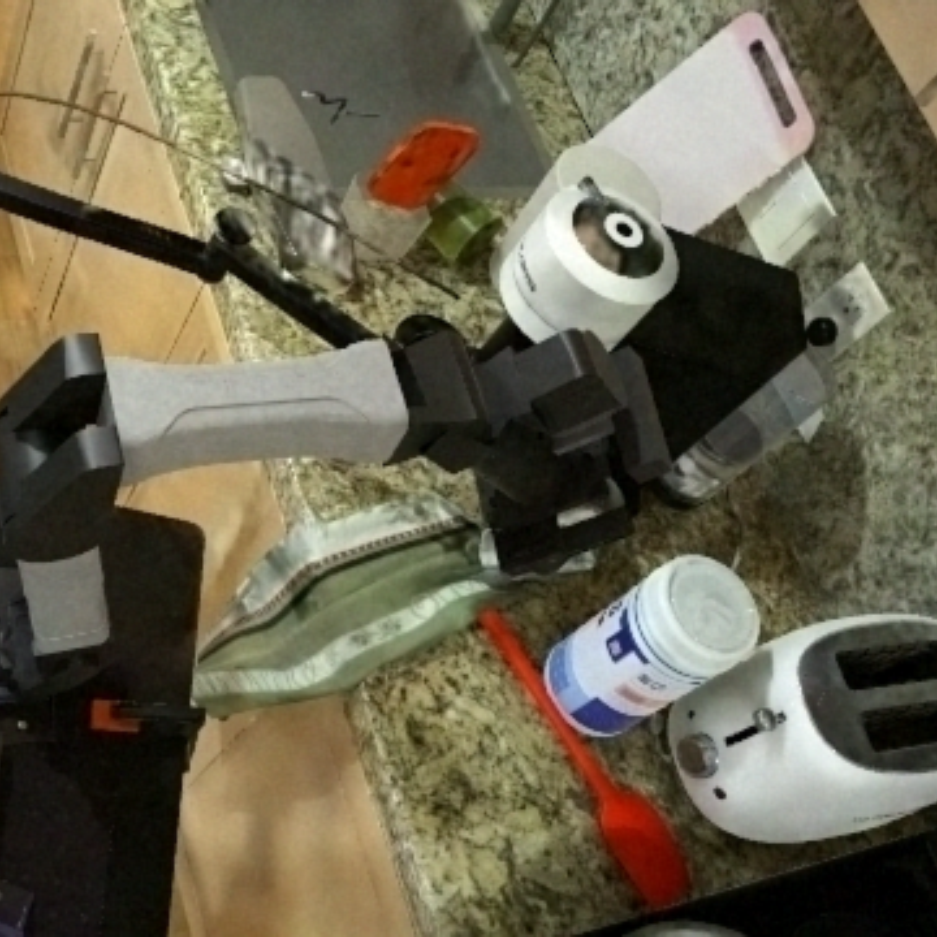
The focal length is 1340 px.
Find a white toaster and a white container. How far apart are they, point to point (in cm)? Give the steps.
White toaster: pixel (836, 743), depth ≈ 118.5 cm
White container: pixel (628, 675), depth ≈ 122.9 cm
Offset in the image plane ≈ 18.1 cm
Depth offset = 122.9 - 118.5 = 4.4 cm
Straight-line distance = √(offset in the image plane² + depth offset²) = √(18.1² + 4.4²) = 18.6 cm
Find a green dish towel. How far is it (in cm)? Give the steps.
Pixel: (373, 568)
Edges: (349, 512), (420, 650)
Size in the image = √((420 - 349)² + (650 - 512)²) = 155 px
Physical size ≈ 15.7 cm
Depth = focal length · physical size / size in the image = 1340 · 15.7 / 155 = 135.7 cm
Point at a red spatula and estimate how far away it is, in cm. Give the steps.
Pixel: (662, 862)
Edges: (486, 610), (678, 897)
Size in the image = √((678 - 486)² + (897 - 610)²) = 345 px
Physical size ≈ 32.5 cm
Depth = focal length · physical size / size in the image = 1340 · 32.5 / 345 = 126.2 cm
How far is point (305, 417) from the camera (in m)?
0.80
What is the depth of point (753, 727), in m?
1.23
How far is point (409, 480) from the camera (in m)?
1.41
